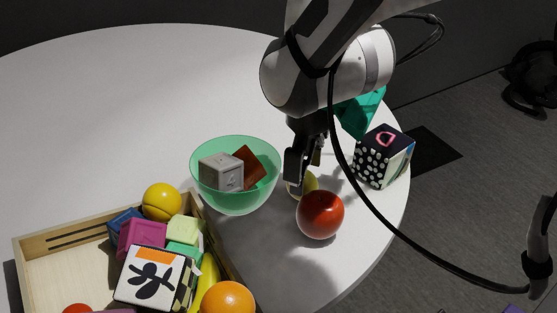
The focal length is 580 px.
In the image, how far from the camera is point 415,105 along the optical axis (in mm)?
2601

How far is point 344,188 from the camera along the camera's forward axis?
103.8 centimetres

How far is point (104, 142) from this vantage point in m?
1.118

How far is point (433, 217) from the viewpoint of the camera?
204.5 centimetres

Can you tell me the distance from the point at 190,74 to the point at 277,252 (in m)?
0.569

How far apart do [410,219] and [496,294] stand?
38.1 centimetres

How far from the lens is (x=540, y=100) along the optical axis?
2507 mm

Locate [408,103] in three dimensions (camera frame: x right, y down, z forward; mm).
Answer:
(585, -238, 2603)

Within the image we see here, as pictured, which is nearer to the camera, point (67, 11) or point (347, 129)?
point (347, 129)

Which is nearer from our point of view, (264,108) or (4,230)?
(4,230)

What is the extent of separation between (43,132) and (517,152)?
1.880 meters

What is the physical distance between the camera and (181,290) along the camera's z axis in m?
0.735

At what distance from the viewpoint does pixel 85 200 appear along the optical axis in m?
0.991

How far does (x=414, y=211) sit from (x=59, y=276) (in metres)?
1.455

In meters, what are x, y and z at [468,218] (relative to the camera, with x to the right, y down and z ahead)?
(0.672, 0.220, 2.047)

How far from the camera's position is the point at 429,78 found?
2580 millimetres

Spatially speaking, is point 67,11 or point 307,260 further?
point 67,11

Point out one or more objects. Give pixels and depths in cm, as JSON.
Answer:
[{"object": "yellow orange fruit", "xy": [160, 210], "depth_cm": 87.3}, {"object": "red apple", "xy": [319, 211], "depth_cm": 89.1}, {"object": "black cube", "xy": [378, 167], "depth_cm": 100.8}]
